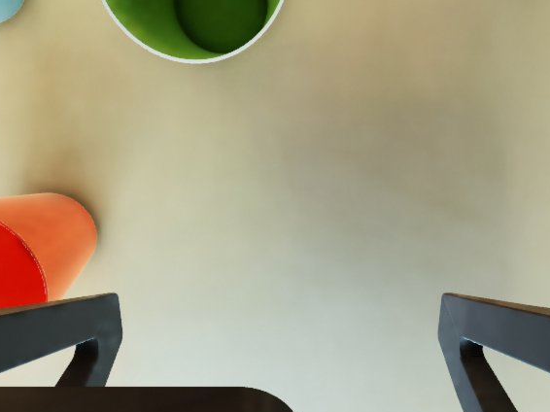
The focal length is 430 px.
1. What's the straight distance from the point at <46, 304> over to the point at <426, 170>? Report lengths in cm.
23.5 centimeters
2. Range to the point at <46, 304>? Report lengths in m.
0.089 meters
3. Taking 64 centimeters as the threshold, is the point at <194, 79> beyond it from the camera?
No
